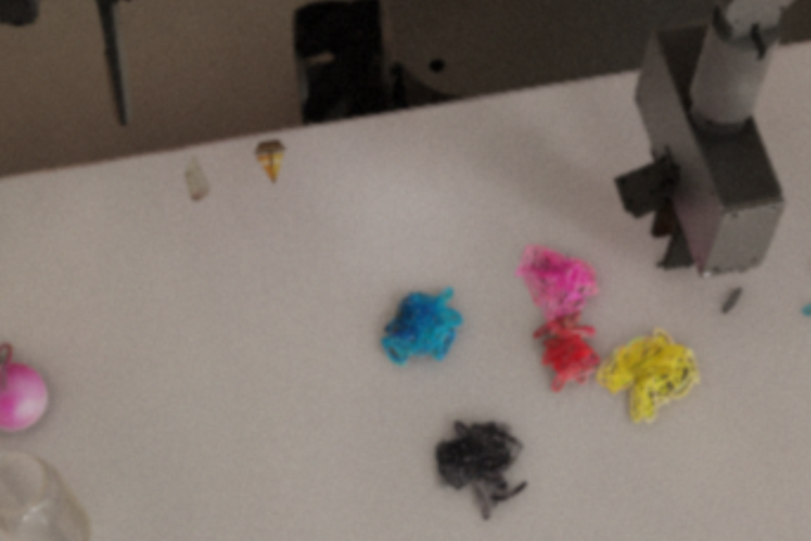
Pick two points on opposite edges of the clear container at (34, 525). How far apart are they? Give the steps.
Physical size ≈ 5.2 cm
Edge pixels: (2, 534), (66, 483)
Apparent size = √((66 - 2)² + (534 - 483)²) = 82 px
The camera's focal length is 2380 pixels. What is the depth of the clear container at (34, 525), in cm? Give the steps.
Depth = focal length × physical size / apparent size = 2380 × 5.2 / 82 = 150.9 cm
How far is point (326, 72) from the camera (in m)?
2.059
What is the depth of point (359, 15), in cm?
209.8
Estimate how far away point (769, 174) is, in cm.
152.8
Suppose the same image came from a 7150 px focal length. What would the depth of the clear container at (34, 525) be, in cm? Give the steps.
Depth = focal length × physical size / apparent size = 7150 × 5.2 / 82 = 453.4 cm
